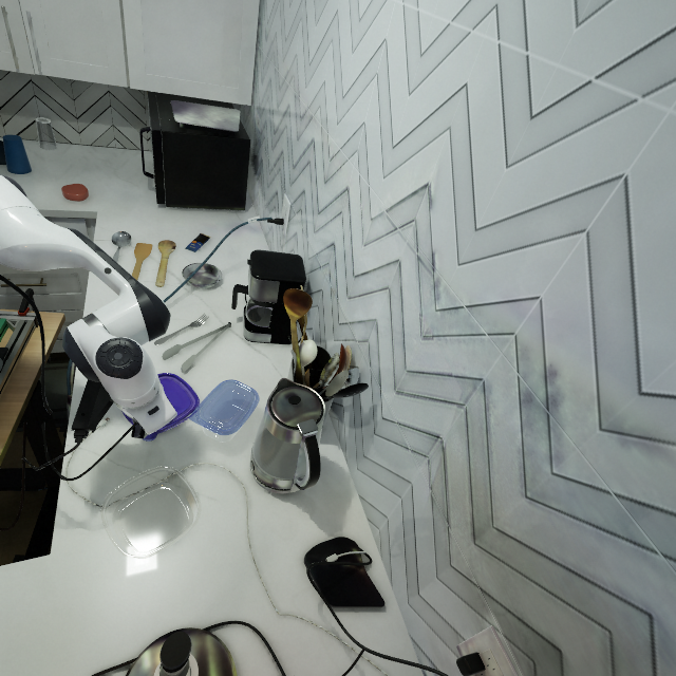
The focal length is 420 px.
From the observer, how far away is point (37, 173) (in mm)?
1748

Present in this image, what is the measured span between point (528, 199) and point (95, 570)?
0.958m

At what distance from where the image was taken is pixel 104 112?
77.44 inches

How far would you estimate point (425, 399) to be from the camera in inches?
28.80

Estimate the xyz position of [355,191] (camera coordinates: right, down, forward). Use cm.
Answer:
(3.9, -33.1, 94.6)

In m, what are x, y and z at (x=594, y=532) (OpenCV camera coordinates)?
(0.274, 0.209, 0.448)

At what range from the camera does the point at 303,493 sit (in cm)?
99.3

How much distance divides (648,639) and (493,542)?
0.672 ft

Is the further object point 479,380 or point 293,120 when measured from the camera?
point 293,120

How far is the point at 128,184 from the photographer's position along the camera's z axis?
1.855 meters

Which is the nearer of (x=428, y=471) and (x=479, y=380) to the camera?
(x=479, y=380)

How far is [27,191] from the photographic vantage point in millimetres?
1637

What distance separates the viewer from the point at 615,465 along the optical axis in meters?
0.422

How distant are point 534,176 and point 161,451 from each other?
0.937m

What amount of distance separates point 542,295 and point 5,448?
1.328 meters

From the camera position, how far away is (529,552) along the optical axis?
1.744ft

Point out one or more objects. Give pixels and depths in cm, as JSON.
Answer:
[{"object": "wooden spoon", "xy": [300, 298], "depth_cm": 107.0}, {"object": "electric kettle", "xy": [297, 450], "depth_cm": 87.6}, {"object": "black scale", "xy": [344, 589], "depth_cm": 84.7}, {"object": "light blue lid", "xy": [229, 411], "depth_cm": 102.8}, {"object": "clear plastic container", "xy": [167, 509], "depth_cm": 89.4}]
